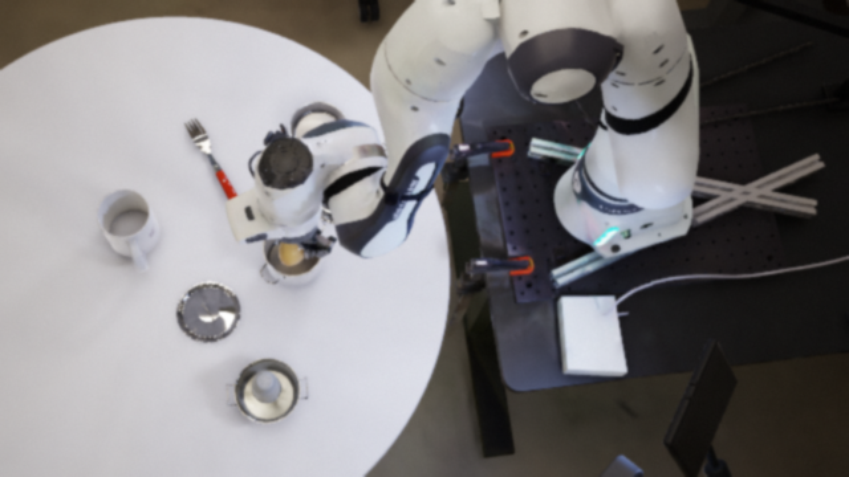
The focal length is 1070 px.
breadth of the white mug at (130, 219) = 0.08 m
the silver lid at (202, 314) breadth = 0.10 m
